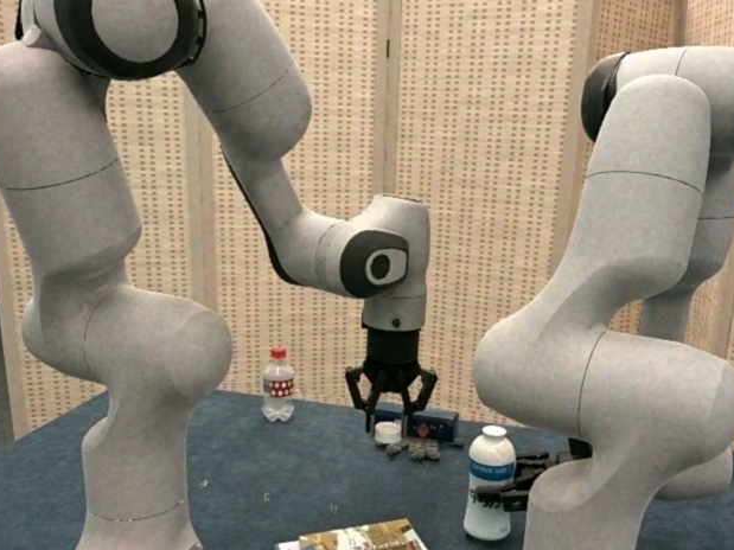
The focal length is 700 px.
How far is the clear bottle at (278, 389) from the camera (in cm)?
142.5
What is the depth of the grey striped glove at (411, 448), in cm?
131.5
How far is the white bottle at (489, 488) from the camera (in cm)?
101.7
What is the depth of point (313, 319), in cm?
199.9
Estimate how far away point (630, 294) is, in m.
0.658
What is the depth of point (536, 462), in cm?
101.4
